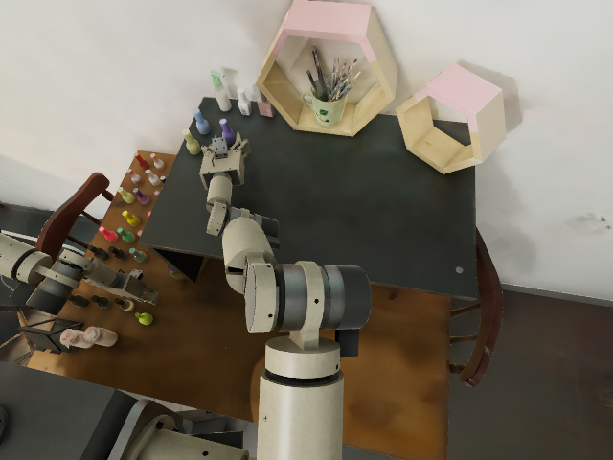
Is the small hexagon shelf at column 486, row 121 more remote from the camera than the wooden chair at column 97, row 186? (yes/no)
no
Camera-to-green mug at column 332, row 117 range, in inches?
32.3 inches
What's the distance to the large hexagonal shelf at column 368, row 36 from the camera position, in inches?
24.7 inches
